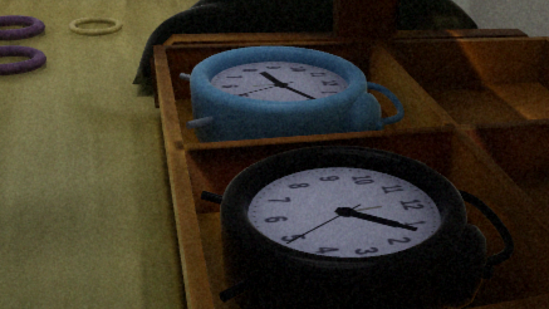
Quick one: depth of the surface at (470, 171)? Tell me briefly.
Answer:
The surface at (470, 171) is at a depth of 11.6in.
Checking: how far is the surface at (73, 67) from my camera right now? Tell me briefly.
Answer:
The surface at (73, 67) lies at roughly 19.3in from the camera.
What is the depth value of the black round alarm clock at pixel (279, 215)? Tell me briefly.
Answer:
The depth of the black round alarm clock at pixel (279, 215) is 9.7in.
